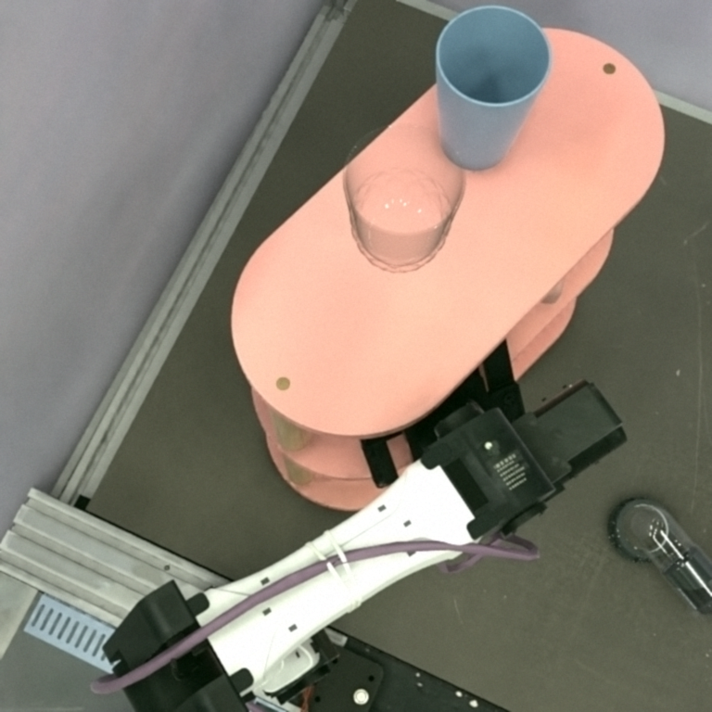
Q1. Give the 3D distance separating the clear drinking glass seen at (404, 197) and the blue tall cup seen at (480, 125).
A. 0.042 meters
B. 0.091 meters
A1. B. 0.091 meters

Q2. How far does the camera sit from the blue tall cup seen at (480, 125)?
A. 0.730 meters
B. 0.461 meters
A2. A. 0.730 meters

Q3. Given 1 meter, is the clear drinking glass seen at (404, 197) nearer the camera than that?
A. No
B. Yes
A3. B. Yes

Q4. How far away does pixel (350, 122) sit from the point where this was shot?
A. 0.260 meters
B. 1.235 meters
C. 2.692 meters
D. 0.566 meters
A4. B. 1.235 meters

